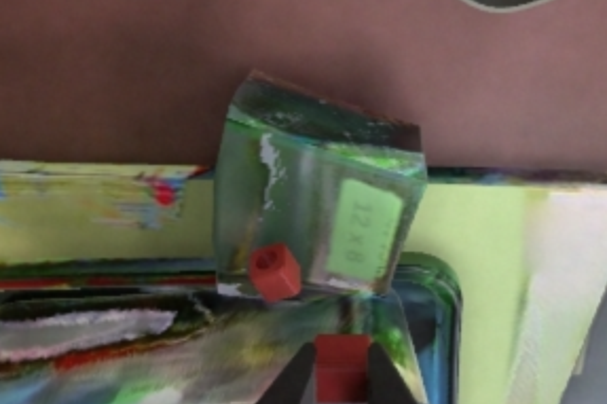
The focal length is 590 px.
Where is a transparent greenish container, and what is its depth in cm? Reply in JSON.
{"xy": [339, 189], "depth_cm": 16.0}
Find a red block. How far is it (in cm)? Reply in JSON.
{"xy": [269, 261], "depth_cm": 16.8}
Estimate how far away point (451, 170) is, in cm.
19.0
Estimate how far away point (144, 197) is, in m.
0.188
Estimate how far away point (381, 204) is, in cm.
16.2
